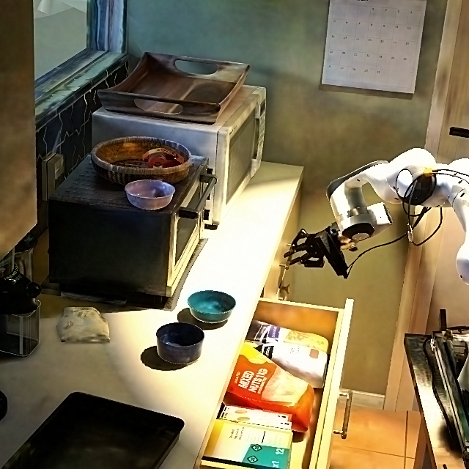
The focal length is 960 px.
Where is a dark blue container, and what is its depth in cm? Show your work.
Location: (173, 348)
Edges: (156, 343), (203, 343)
Size in pixels = 203 - 156 = 47 px
True size: about 10.3 cm
Depth = focal length * true size / size in pixels = 960 * 10.3 / 47 = 210.4 cm
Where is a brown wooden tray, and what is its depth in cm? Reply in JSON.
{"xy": [190, 104], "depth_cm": 265.4}
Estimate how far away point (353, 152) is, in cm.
326.0
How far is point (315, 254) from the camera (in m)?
2.90
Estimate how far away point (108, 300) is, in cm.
232.9
